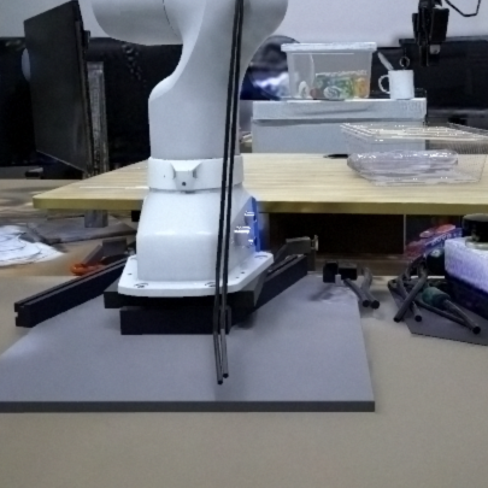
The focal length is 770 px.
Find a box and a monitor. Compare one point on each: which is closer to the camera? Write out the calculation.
Box: pixel (484, 288), depth ≈ 91.7 cm
Monitor: pixel (77, 107), depth ≈ 155.8 cm
Compare the depths: 91.7 < 155.8
Closer to the camera: box
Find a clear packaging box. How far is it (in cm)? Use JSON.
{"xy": [462, 159], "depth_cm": 136.6}
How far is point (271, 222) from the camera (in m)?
2.33
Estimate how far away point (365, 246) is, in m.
2.44
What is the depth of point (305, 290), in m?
1.02
